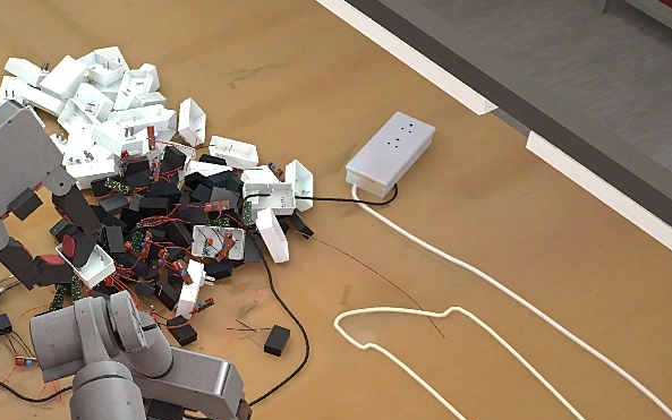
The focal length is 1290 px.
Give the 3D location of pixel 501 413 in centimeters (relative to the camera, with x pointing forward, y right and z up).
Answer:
(202.6, 25.6, -31.6)

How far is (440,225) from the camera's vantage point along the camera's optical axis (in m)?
2.33

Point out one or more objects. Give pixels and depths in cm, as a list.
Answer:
- empty white box (99,268): 195.3 cm

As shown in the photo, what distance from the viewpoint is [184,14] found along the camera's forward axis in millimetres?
2726

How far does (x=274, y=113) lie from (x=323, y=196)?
249 millimetres

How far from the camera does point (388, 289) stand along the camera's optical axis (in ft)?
7.20

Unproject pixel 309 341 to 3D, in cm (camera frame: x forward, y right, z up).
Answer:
(208.7, -4.2, -21.2)

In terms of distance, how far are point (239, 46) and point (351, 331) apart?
797 millimetres

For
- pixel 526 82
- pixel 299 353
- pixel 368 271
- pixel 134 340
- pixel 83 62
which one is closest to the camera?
pixel 526 82

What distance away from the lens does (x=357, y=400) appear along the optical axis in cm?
201.0

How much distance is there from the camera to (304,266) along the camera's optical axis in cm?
221.1

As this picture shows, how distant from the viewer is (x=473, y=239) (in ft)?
7.58

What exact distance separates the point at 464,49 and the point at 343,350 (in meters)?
1.00

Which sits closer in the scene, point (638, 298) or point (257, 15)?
point (638, 298)

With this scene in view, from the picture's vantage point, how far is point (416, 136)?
2.44 metres

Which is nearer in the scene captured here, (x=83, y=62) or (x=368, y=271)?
(x=368, y=271)

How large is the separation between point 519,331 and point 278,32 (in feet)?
2.97

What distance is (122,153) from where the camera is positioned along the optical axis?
7.294 feet
